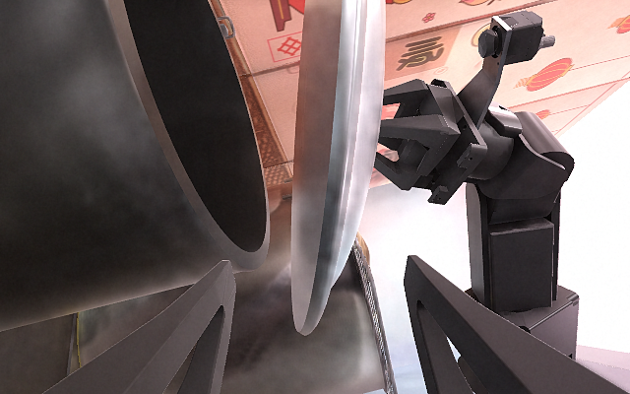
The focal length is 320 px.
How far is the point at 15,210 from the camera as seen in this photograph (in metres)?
0.164

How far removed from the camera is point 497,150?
10.31 inches

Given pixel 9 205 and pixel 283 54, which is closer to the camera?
pixel 9 205

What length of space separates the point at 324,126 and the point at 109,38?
105 mm

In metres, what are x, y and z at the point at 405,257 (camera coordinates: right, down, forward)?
(0.525, 0.353, 1.851)

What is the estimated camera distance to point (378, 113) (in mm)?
143

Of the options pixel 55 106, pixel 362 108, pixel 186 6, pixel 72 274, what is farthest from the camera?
pixel 186 6

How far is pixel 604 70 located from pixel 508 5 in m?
0.710

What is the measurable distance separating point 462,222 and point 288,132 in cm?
134.2

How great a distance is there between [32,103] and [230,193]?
0.283 metres

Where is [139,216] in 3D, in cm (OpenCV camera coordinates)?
(-9.7, 1.1, 17.5)

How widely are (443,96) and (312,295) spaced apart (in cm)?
21.1

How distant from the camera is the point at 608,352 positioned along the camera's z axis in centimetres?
105.4

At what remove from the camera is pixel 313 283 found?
0.136 meters

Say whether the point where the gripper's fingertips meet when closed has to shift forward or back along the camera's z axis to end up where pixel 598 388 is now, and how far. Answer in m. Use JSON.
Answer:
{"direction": "back", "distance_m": 0.062}

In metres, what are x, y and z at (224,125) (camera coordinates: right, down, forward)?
(-0.127, -0.101, 0.448)

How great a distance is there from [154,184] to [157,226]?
0.093 feet

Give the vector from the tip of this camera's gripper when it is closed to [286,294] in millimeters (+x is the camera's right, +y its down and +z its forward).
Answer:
(-44, 121, 368)

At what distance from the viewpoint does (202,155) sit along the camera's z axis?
0.449 m

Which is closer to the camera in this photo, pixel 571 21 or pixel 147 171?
pixel 147 171

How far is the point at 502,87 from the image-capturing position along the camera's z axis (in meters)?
1.074

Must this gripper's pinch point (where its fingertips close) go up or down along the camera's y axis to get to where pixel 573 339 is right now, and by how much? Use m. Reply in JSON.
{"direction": "down", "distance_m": 0.142}

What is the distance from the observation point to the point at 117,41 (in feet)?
0.465

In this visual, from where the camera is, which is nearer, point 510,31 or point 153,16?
point 510,31

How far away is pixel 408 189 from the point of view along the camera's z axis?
0.273m

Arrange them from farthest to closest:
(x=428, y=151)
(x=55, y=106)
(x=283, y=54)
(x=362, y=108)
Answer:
(x=283, y=54) > (x=428, y=151) > (x=55, y=106) > (x=362, y=108)

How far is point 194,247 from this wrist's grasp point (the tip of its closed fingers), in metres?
0.116
